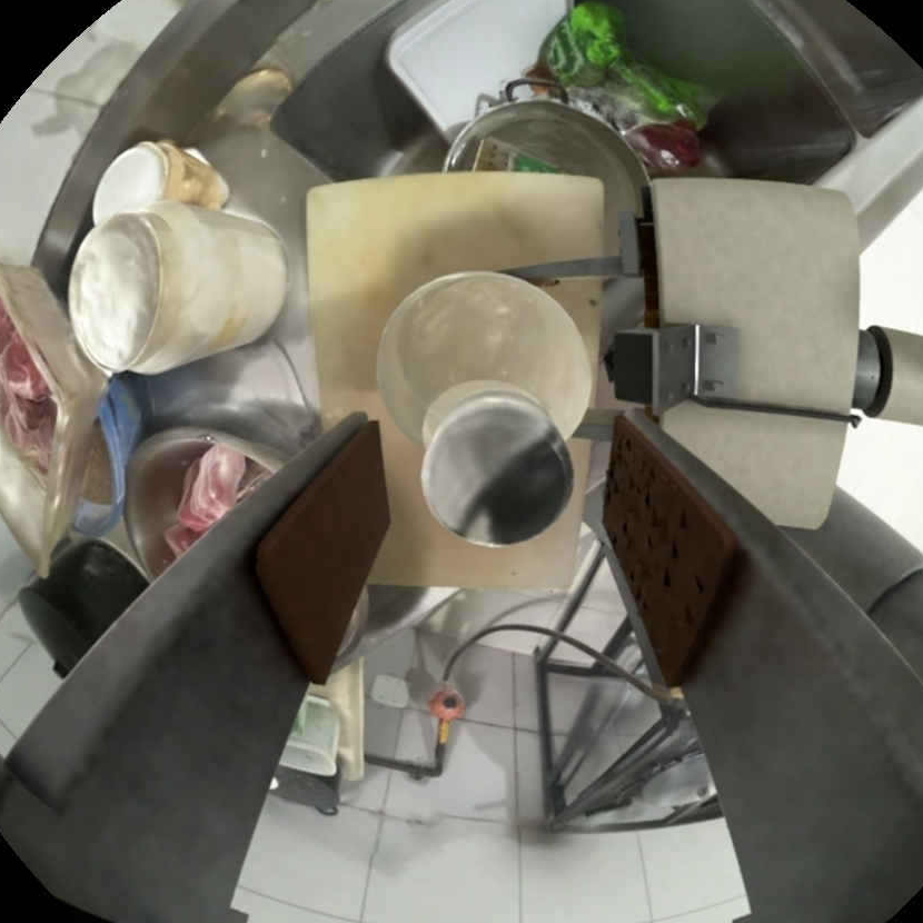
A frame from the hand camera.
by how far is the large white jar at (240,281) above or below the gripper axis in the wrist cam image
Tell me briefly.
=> Should be 2.4 in up.
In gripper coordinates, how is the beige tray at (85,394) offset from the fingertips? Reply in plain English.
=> 11.3 in left, 0.4 in up and 4.3 in forward to reach the beige tray at (85,394).
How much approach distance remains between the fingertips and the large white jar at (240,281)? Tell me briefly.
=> Roughly 6.6 in.
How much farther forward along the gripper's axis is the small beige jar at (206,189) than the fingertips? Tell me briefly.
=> I'd say 8.8 in.
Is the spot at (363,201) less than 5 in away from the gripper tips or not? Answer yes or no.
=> no
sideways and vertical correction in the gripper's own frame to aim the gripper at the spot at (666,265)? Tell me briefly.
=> Shift 2.5 in right and 2.1 in up.
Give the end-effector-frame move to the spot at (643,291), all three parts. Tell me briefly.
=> Roughly 6.0 in right, 2.1 in up and 13.6 in forward.
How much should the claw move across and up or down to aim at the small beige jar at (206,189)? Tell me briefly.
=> Just 9.5 in left and 6.2 in up.
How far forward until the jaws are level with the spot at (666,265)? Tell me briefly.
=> That'd be 2.8 in.
